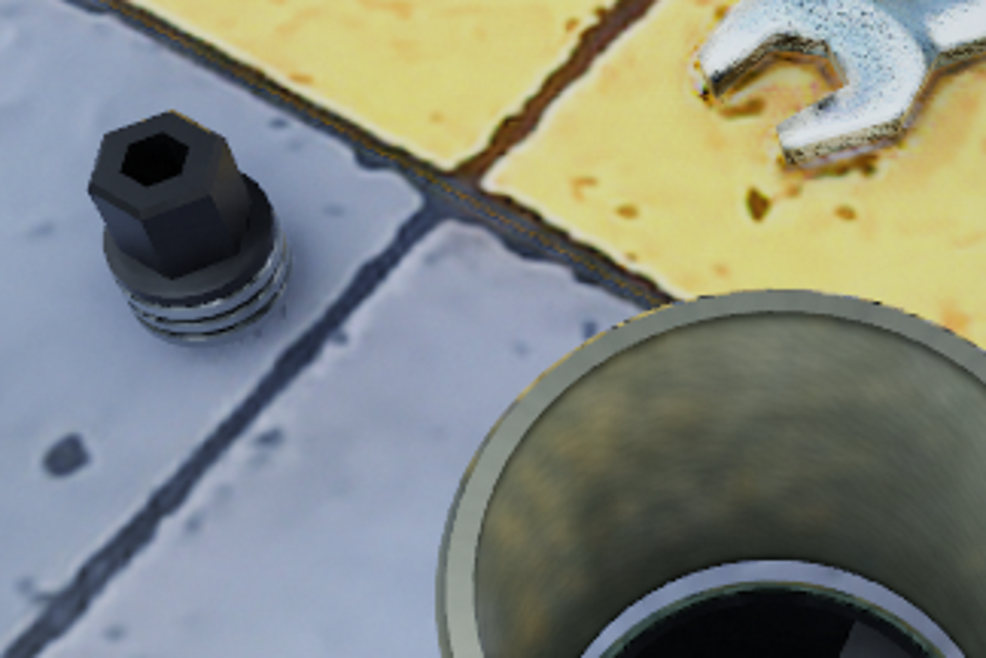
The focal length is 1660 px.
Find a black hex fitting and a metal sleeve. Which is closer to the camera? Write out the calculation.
Black hex fitting: pixel (223, 260), depth ~ 31.0 cm
Metal sleeve: pixel (634, 513), depth ~ 20.9 cm
Comparison: 20.9 < 31.0
Closer: metal sleeve
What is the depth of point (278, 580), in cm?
29.7
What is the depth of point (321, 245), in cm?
33.5
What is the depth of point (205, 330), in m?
0.316
